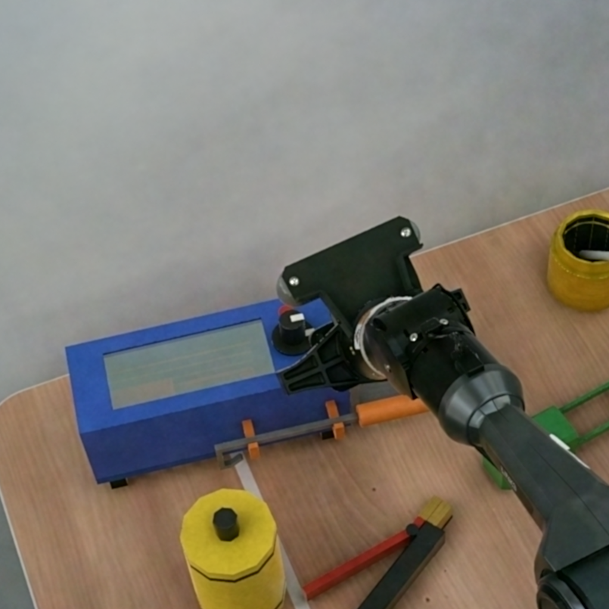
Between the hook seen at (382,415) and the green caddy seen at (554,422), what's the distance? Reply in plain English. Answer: About 0.5 feet apart.
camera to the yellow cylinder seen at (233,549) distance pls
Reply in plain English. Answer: 4.0 feet or so.
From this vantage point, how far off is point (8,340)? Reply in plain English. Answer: Maybe 4.6 feet.
